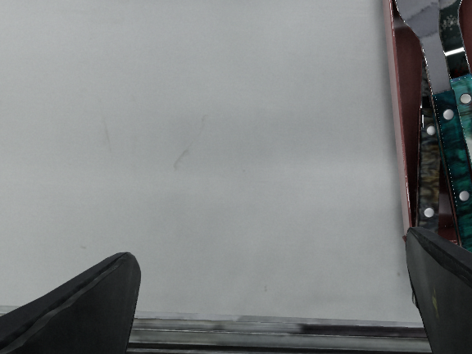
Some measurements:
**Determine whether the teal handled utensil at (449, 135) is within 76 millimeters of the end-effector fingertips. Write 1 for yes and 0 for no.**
0

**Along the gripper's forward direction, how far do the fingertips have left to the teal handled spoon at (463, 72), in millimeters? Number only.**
119

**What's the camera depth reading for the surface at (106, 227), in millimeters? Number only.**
298

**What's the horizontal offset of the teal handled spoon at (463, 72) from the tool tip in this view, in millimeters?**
right: 105

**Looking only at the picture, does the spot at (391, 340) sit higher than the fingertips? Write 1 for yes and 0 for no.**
0

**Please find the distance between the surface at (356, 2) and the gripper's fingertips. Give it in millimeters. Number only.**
178

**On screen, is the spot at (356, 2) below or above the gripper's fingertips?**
above

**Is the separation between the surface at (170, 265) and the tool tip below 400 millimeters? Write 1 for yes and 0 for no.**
1

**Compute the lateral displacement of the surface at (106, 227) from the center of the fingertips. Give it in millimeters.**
left: 107

